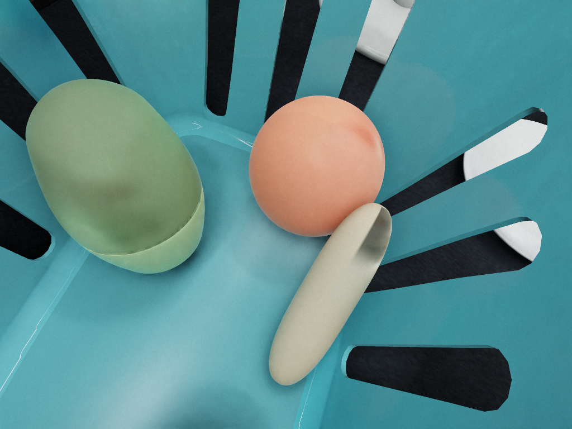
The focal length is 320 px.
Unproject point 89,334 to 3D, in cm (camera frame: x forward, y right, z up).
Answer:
(12.2, -7.4, -4.5)

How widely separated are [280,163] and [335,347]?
0.077 metres

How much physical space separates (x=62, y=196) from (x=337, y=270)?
8.2 cm

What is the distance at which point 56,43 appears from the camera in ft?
0.349

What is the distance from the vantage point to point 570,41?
83mm

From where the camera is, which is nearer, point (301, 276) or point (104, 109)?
point (104, 109)

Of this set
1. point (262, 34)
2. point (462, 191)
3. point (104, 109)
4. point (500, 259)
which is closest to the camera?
point (104, 109)

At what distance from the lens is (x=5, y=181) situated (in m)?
0.104

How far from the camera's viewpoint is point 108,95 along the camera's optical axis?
0.082m

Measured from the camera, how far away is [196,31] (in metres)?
0.134

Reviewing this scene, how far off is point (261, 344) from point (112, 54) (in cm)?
12.8

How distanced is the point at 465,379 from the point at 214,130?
0.164 m

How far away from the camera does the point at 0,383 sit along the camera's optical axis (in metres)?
0.111

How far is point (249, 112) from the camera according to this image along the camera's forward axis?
0.158 metres

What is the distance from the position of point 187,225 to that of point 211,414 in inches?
2.71

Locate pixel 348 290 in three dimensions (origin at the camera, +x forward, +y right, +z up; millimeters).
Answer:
(108, 21, -25)

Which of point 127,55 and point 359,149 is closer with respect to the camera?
point 359,149

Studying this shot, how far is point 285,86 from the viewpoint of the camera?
19.5cm

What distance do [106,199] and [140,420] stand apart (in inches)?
3.17

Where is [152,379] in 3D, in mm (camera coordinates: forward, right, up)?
(119, -49, -60)

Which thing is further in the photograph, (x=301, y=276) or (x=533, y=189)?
(x=301, y=276)

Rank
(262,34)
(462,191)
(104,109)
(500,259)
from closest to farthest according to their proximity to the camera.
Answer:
(104,109) → (462,191) → (262,34) → (500,259)

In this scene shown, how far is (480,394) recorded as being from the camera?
0.446ft
